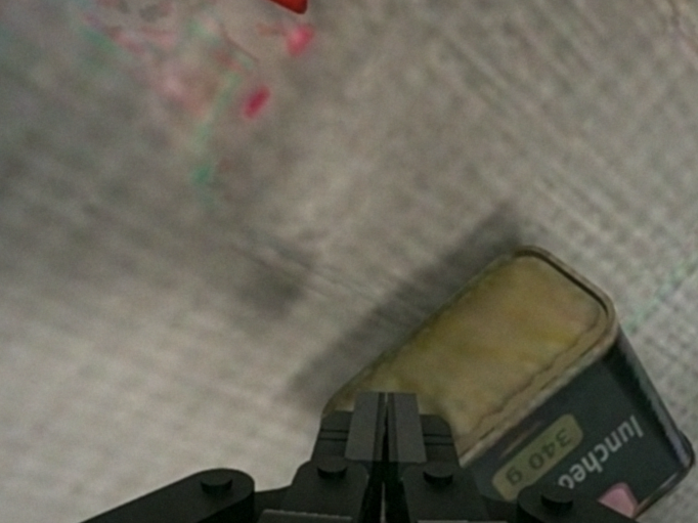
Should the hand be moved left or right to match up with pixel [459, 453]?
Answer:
I'd say right.
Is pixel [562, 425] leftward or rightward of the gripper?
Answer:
Pixel [562, 425]? right.
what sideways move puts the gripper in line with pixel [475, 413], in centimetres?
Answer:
From here, 2.4cm to the right.
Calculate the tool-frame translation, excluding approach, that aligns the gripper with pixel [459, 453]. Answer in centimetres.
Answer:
It's 1.9cm to the right and 1.4cm down.
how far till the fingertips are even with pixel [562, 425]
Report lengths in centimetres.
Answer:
Pixel [562, 425] is 3.4cm ahead.
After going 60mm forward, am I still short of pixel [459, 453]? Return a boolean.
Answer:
False
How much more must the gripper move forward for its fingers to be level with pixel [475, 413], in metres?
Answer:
About 0.032m along the axis.
